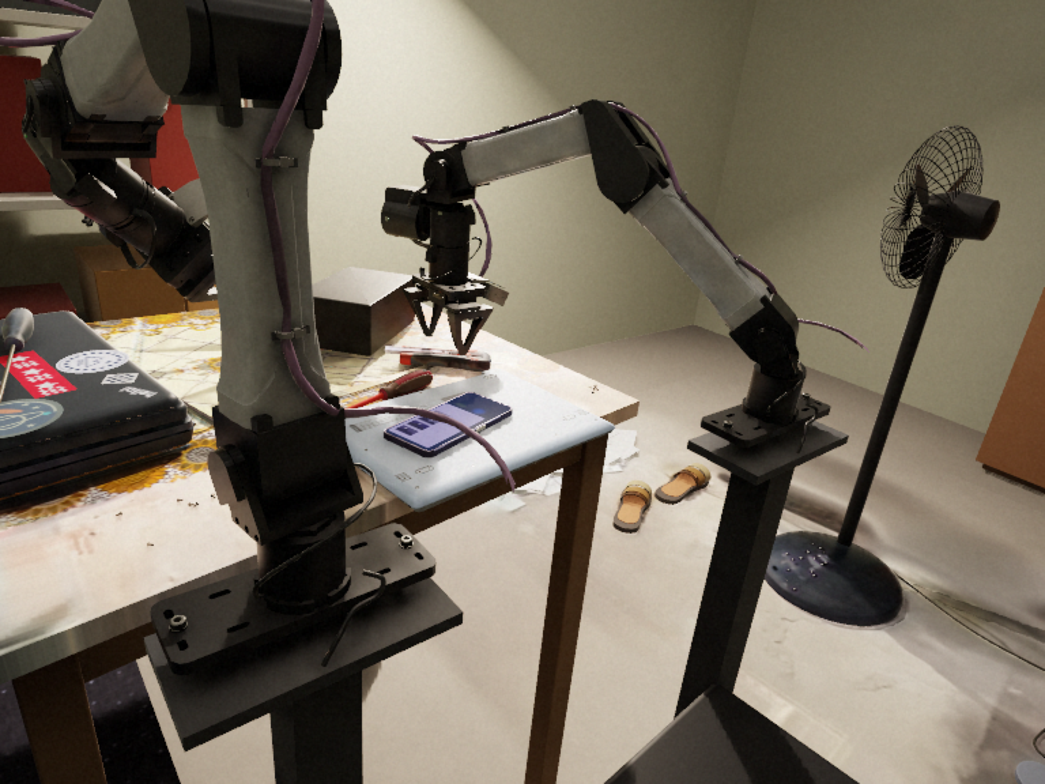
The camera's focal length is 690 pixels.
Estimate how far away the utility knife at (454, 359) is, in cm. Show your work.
Real size ≈ 13.8 cm
Edges: (400, 356), (491, 361)
Apparent size = √((491 - 400)² + (361 - 356)²) = 91 px
Distance = focal length · real size / apparent size = 690 · 13.8 / 91 = 104.6 cm
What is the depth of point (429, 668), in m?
1.682
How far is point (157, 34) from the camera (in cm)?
37.4
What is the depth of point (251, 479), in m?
0.459
